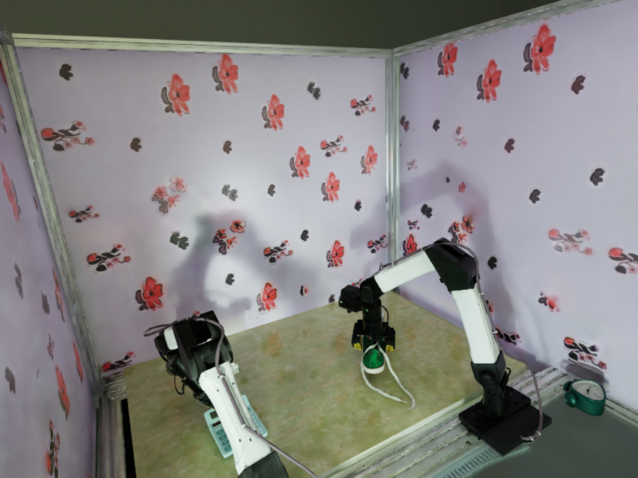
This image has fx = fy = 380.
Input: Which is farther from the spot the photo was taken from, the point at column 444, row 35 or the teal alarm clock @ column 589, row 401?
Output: The point at column 444, row 35
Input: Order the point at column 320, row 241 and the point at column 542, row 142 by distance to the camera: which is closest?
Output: The point at column 542, row 142
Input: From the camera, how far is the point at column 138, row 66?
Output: 111.4 cm
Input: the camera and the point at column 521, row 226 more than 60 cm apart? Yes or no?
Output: Yes
